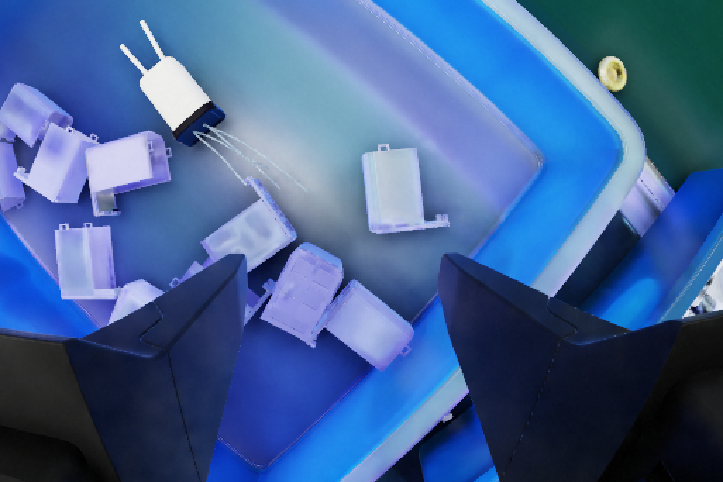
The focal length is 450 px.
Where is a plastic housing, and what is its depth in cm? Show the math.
Position in the image: (299, 299)
Edge pixels: (283, 329), (325, 251)
Size in the image = sqrt((325 - 283)^2 + (329 - 251)^2) = 89 px
Actual size ≈ 4.4 cm
Depth = focal length * actual size / size in the image = 450 * 4.4 / 89 = 22.2 cm
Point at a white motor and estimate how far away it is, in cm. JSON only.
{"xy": [181, 114], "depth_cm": 22.0}
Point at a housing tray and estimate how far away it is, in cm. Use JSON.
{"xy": [89, 261], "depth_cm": 22.2}
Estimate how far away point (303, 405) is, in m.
0.242
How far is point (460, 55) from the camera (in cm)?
21.4
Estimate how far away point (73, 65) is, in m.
0.252
